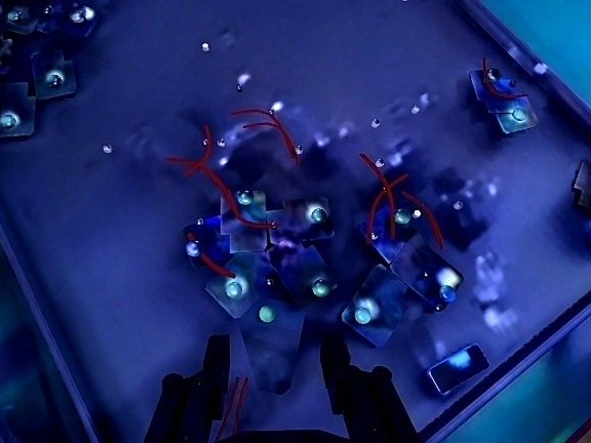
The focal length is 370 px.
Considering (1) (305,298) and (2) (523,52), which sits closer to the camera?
(1) (305,298)

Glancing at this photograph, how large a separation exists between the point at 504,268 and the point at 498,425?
0.258 ft

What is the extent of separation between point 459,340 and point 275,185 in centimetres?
12.6

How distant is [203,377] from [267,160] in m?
0.122

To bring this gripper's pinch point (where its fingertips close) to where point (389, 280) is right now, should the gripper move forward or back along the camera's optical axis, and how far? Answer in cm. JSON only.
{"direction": "forward", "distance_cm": 2.5}

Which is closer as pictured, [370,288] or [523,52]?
[370,288]

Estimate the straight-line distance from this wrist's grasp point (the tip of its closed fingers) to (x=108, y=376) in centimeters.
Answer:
8.2

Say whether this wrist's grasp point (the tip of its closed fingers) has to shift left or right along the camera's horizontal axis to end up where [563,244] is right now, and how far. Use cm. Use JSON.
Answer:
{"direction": "right", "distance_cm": 15.8}

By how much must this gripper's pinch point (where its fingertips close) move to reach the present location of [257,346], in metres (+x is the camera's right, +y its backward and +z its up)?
(-0.010, -0.013, -0.005)

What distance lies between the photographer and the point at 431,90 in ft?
0.776

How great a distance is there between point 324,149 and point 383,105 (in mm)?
49

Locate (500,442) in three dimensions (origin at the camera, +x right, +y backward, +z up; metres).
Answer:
(0.100, -0.186, -0.108)

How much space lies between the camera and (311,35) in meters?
0.242

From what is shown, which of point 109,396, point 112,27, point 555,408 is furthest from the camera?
point 112,27

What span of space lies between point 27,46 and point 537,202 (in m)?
0.322

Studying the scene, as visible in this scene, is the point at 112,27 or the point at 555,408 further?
the point at 112,27

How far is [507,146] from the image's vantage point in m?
0.229

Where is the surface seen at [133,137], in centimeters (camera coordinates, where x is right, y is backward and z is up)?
(-9.4, -20.9, 4.9)

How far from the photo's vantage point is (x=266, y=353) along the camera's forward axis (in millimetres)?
180

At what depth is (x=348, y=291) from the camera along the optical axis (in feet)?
0.634

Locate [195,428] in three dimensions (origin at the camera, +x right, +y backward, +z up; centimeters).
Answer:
(-3.3, -11.8, -6.7)

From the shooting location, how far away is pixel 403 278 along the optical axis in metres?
0.192

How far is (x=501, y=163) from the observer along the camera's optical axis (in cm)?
22.4

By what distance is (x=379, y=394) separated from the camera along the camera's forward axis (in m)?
0.135

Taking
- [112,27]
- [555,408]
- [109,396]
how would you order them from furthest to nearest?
1. [112,27]
2. [555,408]
3. [109,396]

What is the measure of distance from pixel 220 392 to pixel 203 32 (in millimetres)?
215

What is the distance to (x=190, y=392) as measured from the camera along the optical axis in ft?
0.430
